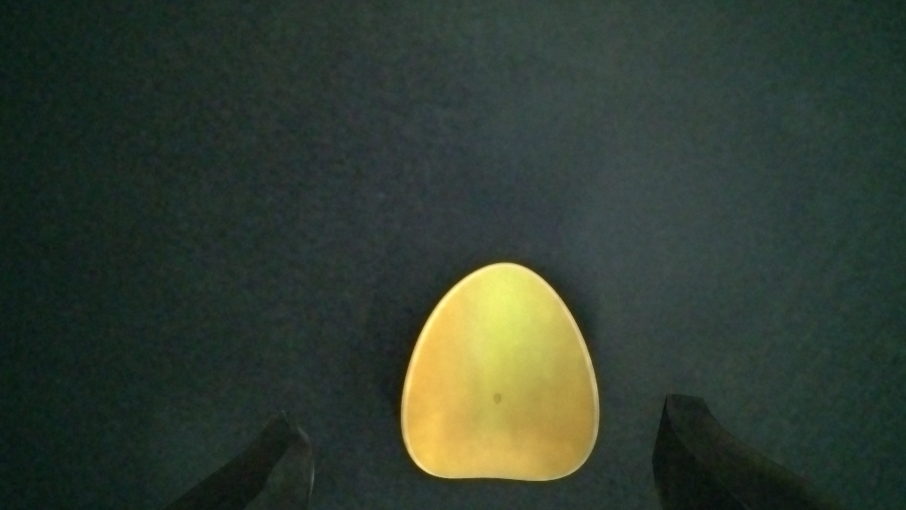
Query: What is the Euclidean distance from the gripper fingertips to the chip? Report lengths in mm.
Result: 17mm
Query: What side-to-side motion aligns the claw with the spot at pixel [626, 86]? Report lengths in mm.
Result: 23mm to the right
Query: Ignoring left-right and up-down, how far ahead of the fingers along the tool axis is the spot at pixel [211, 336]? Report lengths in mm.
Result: 22mm
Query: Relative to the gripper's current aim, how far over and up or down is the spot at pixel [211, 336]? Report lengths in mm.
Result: 53mm to the left and 8mm up
